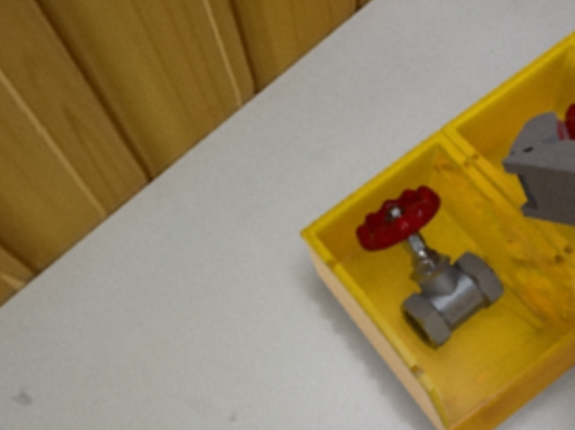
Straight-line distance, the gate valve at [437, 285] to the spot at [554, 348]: 8 centimeters.
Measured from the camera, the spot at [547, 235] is 51 centimeters away.
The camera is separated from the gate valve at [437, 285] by 54 centimeters.
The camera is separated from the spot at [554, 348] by 52 centimeters.
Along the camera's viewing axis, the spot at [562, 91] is 61 centimeters out.
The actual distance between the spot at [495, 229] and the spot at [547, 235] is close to 5 centimeters.
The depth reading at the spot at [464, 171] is 54 centimeters.
